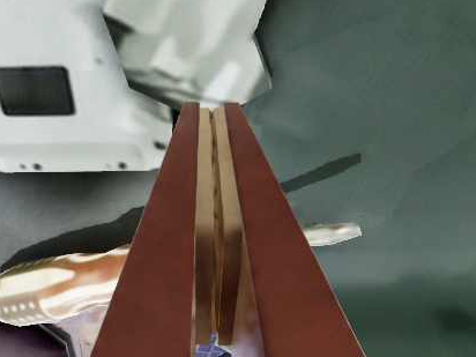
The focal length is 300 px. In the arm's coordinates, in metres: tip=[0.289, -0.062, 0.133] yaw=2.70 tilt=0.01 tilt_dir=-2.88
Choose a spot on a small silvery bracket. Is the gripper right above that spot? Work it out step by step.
Small silvery bracket: pixel (170, 22)
Going straight down, the gripper lands at: (206, 93)
Gap right in the image ≈ -0.012 m
Gap up in the image ≈ 0.024 m
Image right, in the arm's axes = (cos(yaw), sin(yaw)) = (cos(2.70), sin(2.70)) = (-0.904, 0.427)
Image up, in the arm's axes = (-sin(yaw), cos(yaw)) = (-0.427, -0.904)
Move = gap right · image right + gap up · image up = -0.012 · (-0.904, 0.427) + 0.024 · (-0.427, -0.904) = (0.001, -0.027) m
New position = tip + move = (0.289, -0.062) + (0.001, -0.027) = (0.290, -0.089) m
Distance to move = √(0.001² + (-0.027)²) = 0.027 m
Lined up (within 0.02 m)? 0.027 ≥ 0.02, so no
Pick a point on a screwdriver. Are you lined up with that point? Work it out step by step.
Screwdriver: pixel (37, 277)
Going straight down, the gripper lands at: (206, 93)
Gap right in the image ≈ -0.086 m
Gap up in the image ≈ -0.097 m
Image right, in the arm's axes = (cos(yaw), sin(yaw)) = (cos(2.70), sin(2.70)) = (-0.904, 0.427)
Image up, in the arm's axes = (-sin(yaw), cos(yaw)) = (-0.427, -0.904)
Move = gap right · image right + gap up · image up = -0.086 · (-0.904, 0.427) + (-0.097) · (-0.427, -0.904) = (0.119, 0.051) m
New position = tip + move = (0.289, -0.062) + (0.119, 0.051) = (0.408, -0.011) m
Distance to move = √(0.119² + 0.051²) = 0.129 m
Lined up (within 0.02 m)? 0.129 ≥ 0.02, so no
